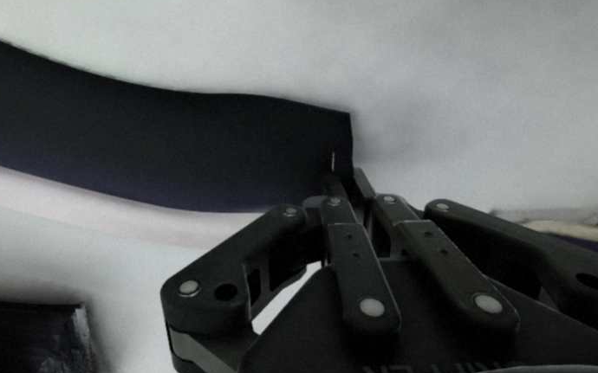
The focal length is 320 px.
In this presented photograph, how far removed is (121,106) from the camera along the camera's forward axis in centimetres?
15.8

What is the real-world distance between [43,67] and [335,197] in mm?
159

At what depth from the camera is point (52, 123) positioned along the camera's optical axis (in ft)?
0.524

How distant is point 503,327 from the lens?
2.76 inches

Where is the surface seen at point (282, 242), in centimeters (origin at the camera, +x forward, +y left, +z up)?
(12.0, 0.7, -2.0)

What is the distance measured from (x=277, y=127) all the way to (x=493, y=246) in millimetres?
107

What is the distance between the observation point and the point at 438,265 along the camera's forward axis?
0.086m

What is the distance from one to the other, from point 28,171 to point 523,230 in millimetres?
236

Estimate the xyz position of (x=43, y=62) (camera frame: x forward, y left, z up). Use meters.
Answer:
(0.146, 0.129, 0.063)

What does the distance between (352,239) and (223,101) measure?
10.3 centimetres

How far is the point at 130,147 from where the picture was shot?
168 mm

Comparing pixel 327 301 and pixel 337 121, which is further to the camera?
pixel 337 121

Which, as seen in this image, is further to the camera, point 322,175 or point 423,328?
point 322,175

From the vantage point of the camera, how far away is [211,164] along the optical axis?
175mm

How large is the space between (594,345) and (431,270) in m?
0.032

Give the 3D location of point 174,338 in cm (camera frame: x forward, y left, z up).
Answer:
(8.4, 3.2, -3.8)

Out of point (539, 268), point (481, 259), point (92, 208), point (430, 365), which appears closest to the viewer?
point (430, 365)

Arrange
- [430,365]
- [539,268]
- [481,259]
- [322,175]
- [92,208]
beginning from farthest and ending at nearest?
[92,208], [322,175], [481,259], [539,268], [430,365]

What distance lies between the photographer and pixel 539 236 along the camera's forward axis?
0.348 feet

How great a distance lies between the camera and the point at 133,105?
158 mm

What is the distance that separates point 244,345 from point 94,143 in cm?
14.6

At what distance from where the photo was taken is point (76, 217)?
0.187m
